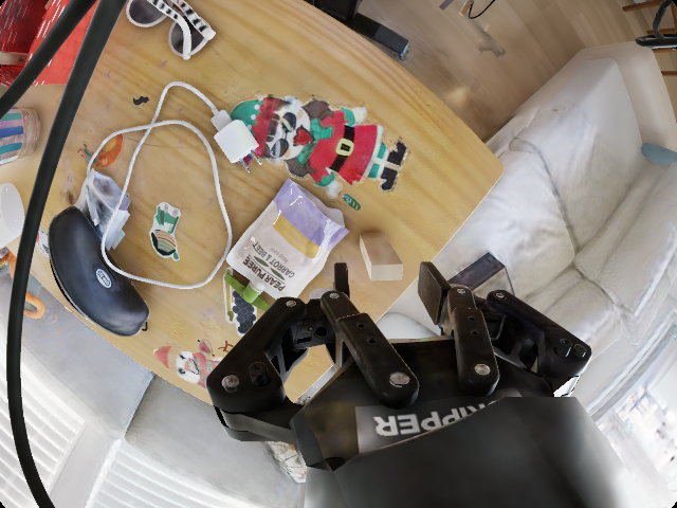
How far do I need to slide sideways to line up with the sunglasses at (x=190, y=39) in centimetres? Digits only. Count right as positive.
-16.1
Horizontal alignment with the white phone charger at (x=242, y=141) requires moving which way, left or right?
left
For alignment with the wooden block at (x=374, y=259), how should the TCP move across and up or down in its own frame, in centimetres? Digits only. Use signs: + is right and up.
(0.4, -1.0)
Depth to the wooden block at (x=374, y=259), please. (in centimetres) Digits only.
22.4
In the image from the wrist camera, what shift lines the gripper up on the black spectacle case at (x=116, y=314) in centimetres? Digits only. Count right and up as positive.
(-25.4, -6.8)
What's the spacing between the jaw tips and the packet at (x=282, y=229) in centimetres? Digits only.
11.9
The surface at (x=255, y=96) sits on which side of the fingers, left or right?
left
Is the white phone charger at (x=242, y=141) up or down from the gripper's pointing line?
up
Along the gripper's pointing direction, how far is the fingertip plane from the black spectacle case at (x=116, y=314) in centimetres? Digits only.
4.5
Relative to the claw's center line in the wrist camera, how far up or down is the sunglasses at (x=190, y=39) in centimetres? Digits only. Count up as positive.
19.1
